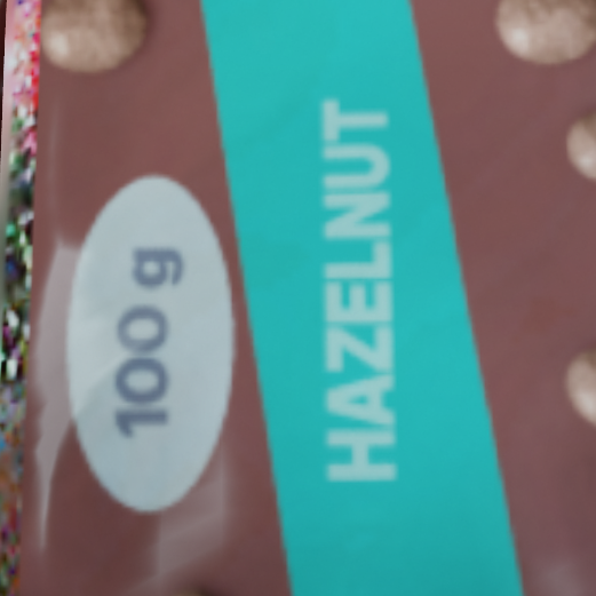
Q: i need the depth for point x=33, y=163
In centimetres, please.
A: ~11.2 centimetres.
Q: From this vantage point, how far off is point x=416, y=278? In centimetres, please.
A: ~10.8 centimetres.
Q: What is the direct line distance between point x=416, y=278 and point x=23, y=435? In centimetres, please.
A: ~4.8 centimetres.
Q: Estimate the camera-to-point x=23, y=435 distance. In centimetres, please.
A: ~10.8 centimetres.
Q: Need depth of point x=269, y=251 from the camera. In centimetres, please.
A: ~10.9 centimetres.
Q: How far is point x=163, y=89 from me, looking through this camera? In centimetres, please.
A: ~11.3 centimetres.
